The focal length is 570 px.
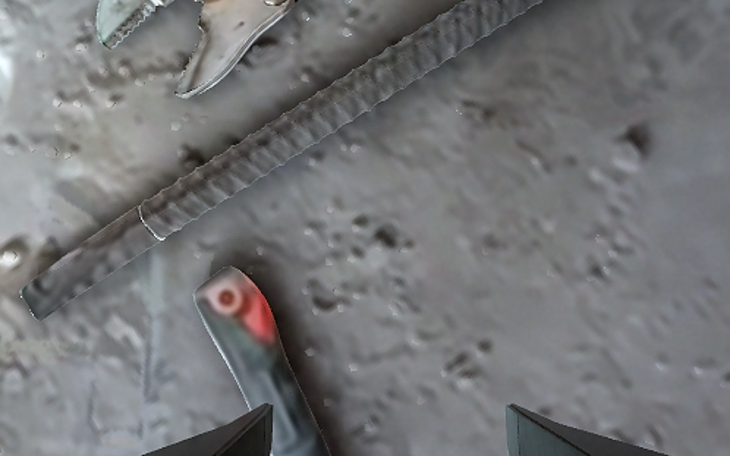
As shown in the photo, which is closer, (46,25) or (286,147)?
(286,147)

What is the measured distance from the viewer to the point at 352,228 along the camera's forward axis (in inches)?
10.17

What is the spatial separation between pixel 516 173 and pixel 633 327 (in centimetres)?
8.6

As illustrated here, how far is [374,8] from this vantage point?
26.2 cm

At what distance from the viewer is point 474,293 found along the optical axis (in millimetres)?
258

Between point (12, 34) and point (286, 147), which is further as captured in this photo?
point (12, 34)

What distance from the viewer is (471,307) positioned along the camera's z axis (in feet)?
0.845

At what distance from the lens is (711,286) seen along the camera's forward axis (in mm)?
254

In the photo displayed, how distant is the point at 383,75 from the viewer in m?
0.241

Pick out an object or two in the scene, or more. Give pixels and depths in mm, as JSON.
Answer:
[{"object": "hammer", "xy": [305, 447], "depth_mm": 240}, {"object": "ribbed steel bar", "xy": [198, 200], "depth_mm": 243}]

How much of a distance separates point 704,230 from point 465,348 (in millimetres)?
119

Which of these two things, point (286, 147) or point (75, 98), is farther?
point (75, 98)

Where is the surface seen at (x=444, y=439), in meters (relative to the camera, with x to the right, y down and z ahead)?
(0.035, 0.093, 0.256)

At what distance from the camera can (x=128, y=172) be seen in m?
0.263

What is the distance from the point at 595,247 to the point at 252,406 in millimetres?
166

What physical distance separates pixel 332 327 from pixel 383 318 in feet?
0.077

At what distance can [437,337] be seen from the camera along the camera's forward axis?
257mm

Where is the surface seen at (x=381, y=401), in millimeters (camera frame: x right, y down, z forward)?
(8, 77, 257)
